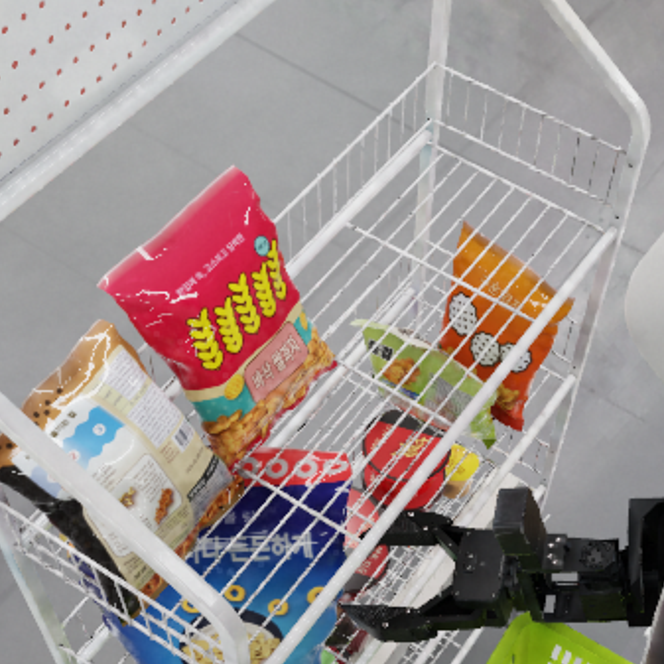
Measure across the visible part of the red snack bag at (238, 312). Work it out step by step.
True size ≈ 14.2 cm
Endpoints: (165, 363), (289, 277)
Size in the image = √((289 - 165)² + (363 - 277)²) = 151 px
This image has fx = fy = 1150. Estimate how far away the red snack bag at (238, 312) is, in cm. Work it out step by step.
Distance = focal length × true size / size in the image = 1150 × 14.2 / 151 = 108.1 cm
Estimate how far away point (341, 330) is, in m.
2.343
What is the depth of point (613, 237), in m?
1.293
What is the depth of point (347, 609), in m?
1.115
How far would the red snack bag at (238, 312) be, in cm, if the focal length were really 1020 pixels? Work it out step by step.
Distance = focal length × true size / size in the image = 1020 × 14.2 / 151 = 95.9 cm
